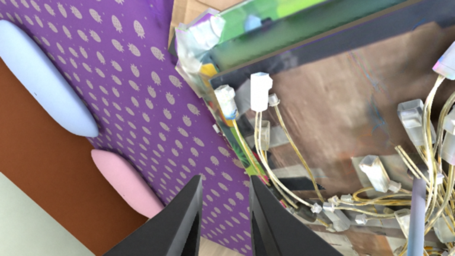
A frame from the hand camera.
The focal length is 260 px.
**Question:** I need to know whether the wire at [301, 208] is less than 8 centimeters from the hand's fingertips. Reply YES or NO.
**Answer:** NO

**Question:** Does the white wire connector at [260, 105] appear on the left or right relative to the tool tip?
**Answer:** right

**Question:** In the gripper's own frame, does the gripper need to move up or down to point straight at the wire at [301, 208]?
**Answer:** down

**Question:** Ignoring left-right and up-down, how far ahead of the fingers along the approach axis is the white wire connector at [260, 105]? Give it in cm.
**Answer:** ~8.0 centimeters

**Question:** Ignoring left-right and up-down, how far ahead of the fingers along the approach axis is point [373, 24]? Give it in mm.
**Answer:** ~56 millimeters

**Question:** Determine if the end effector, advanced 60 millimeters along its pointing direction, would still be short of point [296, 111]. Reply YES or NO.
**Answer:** YES

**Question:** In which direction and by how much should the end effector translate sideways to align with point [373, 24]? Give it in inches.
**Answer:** 3.0 inches right

